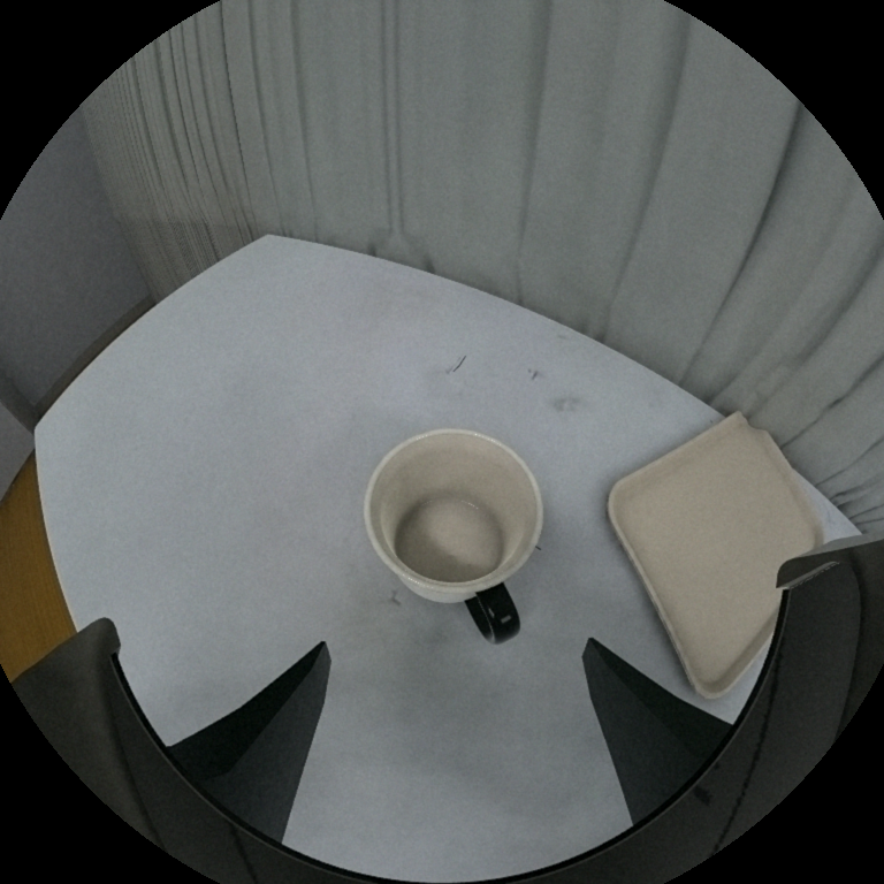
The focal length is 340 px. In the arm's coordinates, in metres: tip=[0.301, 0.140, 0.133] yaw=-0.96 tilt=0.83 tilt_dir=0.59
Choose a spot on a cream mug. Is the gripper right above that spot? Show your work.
Cream mug: pixel (482, 521)
Where the gripper would land: (447, 652)
Gap right in the picture ≈ 0.023 m
Gap up in the picture ≈ 0.082 m
Picture right, in the arm's axes = (cos(yaw), sin(yaw)) = (cos(-0.96), sin(-0.96)) = (0.574, -0.819)
Picture up, in the arm's axes = (-sin(yaw), cos(yaw)) = (0.819, 0.574)
Move = gap right × picture right + gap up × picture up = 0.023 × (0.574, -0.819) + 0.082 × (0.819, 0.574) = (0.080, 0.028) m
New position = tip + move = (0.301, 0.140) + (0.080, 0.028) = (0.381, 0.168) m
Length of the move = √(0.080² + 0.028²) = 0.085 m
Lined up (within 0.02 m)? 0.085 ≥ 0.02, so no
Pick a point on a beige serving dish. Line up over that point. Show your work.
Beige serving dish: pixel (721, 591)
Where the gripper would land: (447, 652)
Gap right in the picture ≈ 0.208 m
Gap up in the picture ≈ 0.012 m
Picture right, in the arm's axes = (cos(yaw), sin(yaw)) = (cos(-0.96), sin(-0.96)) = (0.574, -0.819)
Picture up, in the arm's axes = (-sin(yaw), cos(yaw)) = (0.819, 0.574)
Move = gap right × picture right + gap up × picture up = 0.208 × (0.574, -0.819) + 0.012 × (0.819, 0.574) = (0.129, -0.163) m
New position = tip + move = (0.301, 0.140) + (0.129, -0.163) = (0.430, -0.023) m
Length of the move = √(0.129² + (-0.163)²) = 0.208 m
Lined up to begin with (within 0.02 m)? 0.208 ≥ 0.02, so no
